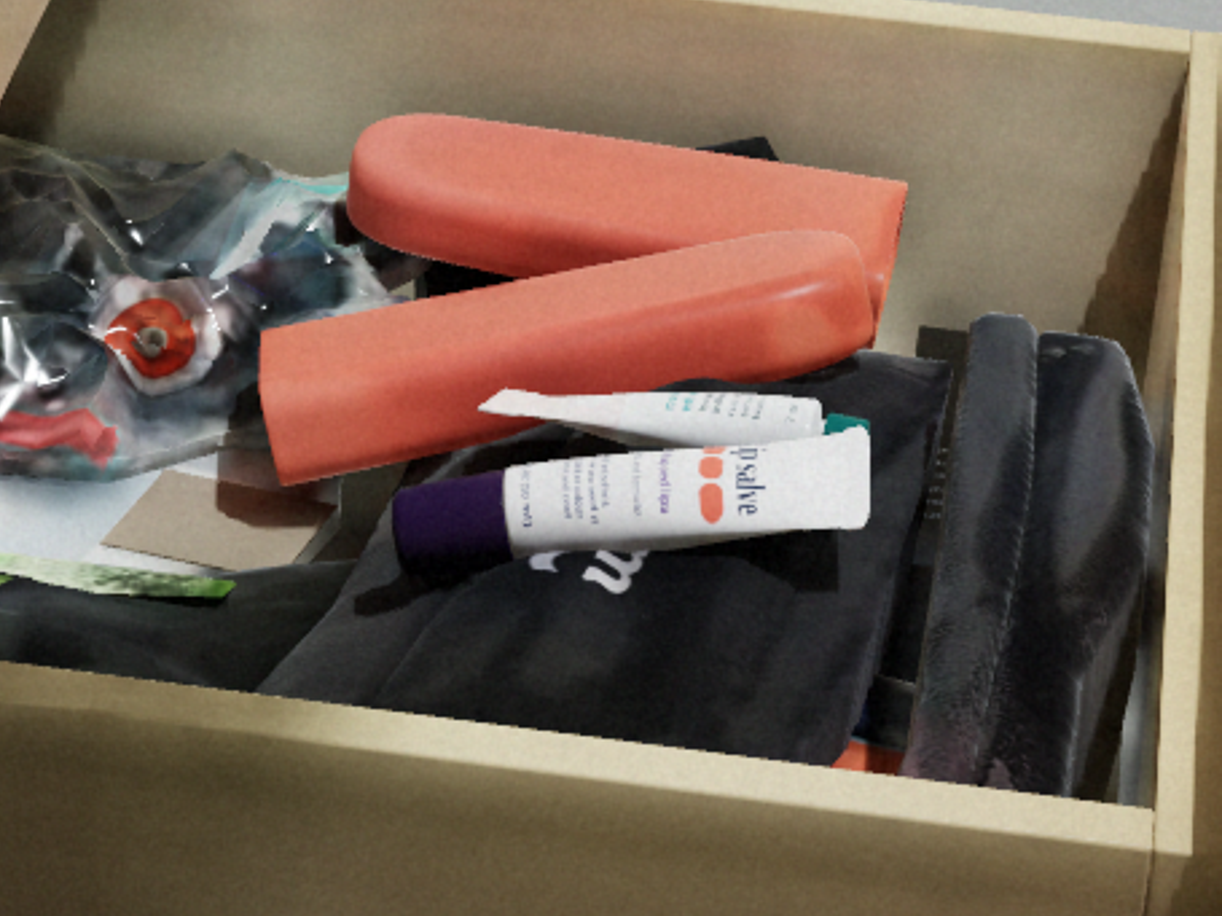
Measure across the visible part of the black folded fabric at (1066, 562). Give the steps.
Actual size ≈ 3.5 cm
Edges: (937, 542), (1146, 575)
Apparent size = √((1146 − 937)² + (575 − 542)²) = 212 px
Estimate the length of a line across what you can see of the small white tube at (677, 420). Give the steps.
Actual size ≈ 5.0 cm
Edges: (545, 419), (824, 423)
Apparent size = √((824 − 545)² + (423 − 419)²) = 279 px
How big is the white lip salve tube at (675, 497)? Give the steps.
Actual size ≈ 6.3 cm
Edges: (505, 516), (869, 477)
Apparent size = √((869 − 505)² + (516 − 477)²) = 366 px
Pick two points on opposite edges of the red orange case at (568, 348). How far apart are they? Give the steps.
Actual size ≈ 11.5 cm
Edges: (263, 410), (866, 289)
Apparent size = √((866 − 263)² + (410 − 289)²) = 615 px
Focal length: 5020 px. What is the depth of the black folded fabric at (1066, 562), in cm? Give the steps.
Distance = focal length × actual size ÷ apparent size = 5020 × 3.5 ÷ 212 = 82.9 cm
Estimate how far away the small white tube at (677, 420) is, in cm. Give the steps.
Distance = focal length × actual size ÷ apparent size = 5020 × 5.0 ÷ 279 = 90.0 cm
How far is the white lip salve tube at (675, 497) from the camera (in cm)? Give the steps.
Distance = focal length × actual size ÷ apparent size = 5020 × 6.3 ÷ 366 = 86.4 cm
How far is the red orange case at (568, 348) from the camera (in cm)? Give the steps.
Distance = focal length × actual size ÷ apparent size = 5020 × 11.5 ÷ 615 = 93.9 cm
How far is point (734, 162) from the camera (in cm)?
100.7
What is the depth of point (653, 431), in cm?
89.6
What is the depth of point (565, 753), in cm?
75.3
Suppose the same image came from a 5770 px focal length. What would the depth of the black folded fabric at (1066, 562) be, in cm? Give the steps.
Distance = focal length × actual size ÷ apparent size = 5770 × 3.5 ÷ 212 = 95.3 cm
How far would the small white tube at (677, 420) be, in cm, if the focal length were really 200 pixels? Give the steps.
Distance = focal length × actual size ÷ apparent size = 200 × 5.0 ÷ 279 = 3.6 cm
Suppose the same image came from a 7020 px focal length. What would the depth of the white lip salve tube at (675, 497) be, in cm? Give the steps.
Distance = focal length × actual size ÷ apparent size = 7020 × 6.3 ÷ 366 = 120.8 cm
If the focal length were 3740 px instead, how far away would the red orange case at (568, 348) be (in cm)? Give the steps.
Distance = focal length × actual size ÷ apparent size = 3740 × 11.5 ÷ 615 = 69.9 cm
